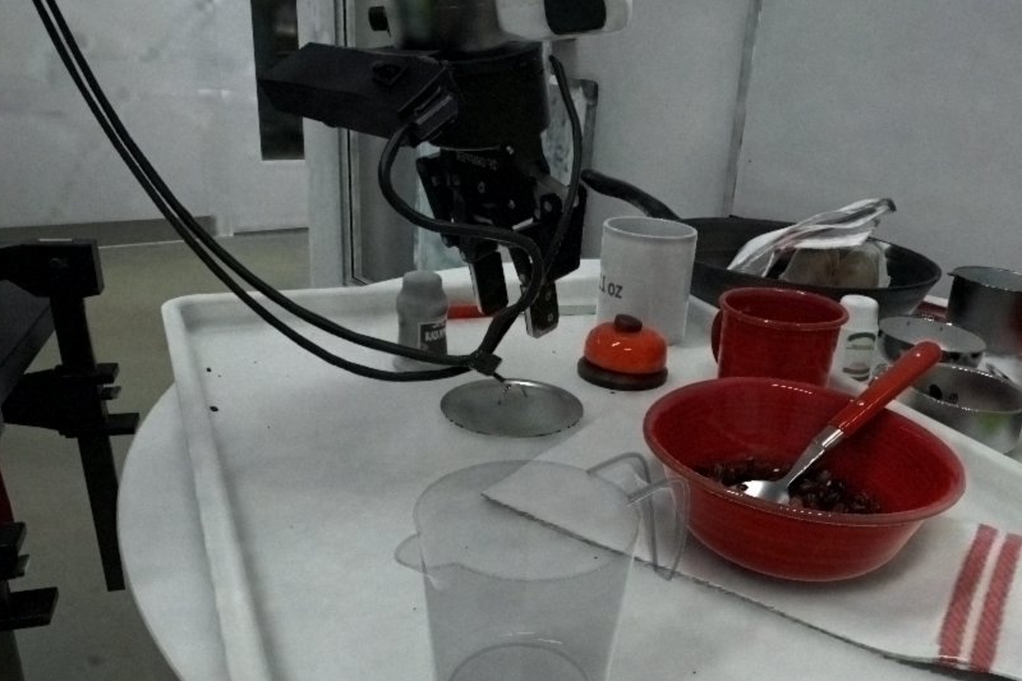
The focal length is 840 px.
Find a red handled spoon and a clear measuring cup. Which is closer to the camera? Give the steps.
Red handled spoon: pixel (888, 387), depth ≈ 48.3 cm
Clear measuring cup: pixel (518, 537), depth ≈ 34.6 cm
Depths: 34.6 < 48.3
Closer to the camera: clear measuring cup
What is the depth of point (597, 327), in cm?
64.8
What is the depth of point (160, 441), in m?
0.503
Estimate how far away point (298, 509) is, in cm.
43.9
